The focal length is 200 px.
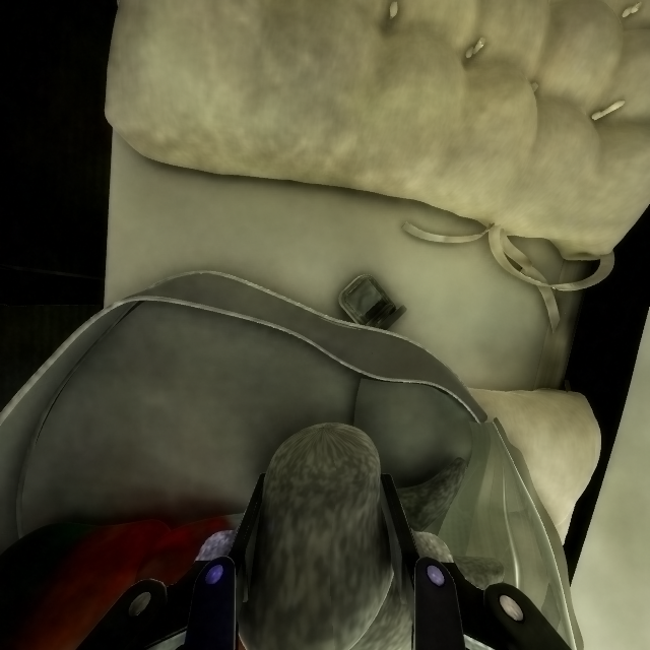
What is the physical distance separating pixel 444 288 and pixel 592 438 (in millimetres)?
185

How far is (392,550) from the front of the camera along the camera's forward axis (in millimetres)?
85

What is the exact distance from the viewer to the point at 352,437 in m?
0.104

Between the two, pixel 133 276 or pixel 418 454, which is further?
pixel 133 276

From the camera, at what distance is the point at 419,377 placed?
0.512ft

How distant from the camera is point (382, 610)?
84 mm

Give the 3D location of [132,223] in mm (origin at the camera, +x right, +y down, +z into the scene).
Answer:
(-153, -80, 160)

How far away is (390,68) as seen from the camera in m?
0.122

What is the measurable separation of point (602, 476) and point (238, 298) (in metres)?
0.389

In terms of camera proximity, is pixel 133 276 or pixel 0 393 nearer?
pixel 133 276

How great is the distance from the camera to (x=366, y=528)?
81 millimetres

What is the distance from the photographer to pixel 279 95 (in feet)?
0.383

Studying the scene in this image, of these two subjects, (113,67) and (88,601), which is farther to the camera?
(113,67)

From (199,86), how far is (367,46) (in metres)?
0.100

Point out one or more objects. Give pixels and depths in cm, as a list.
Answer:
- small rectangular holder [372,299]: 18.9 cm

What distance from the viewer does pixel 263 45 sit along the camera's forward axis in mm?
109

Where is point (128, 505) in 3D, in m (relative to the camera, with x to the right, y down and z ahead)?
(-0.113, 0.104, 0.116)

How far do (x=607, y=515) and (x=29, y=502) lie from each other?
0.447 meters
